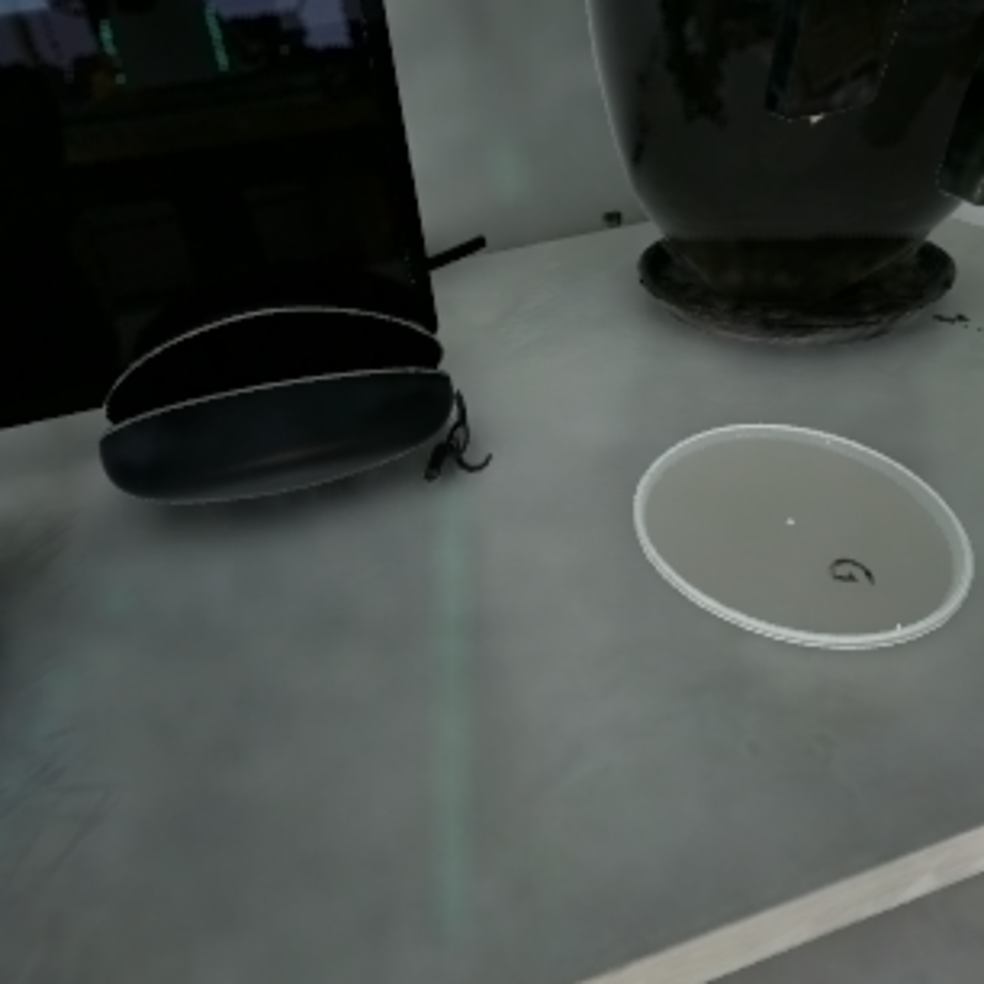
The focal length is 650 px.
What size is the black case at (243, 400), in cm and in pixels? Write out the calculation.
Physical span ≈ 15.5 cm
Edge pixels: (106, 413), (450, 381)
Span in the image = sqrt((450 - 106)^2 + (413 - 381)^2) = 345 px
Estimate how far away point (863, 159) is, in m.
0.283
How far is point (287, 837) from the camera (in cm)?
17.3
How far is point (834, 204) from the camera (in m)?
0.302
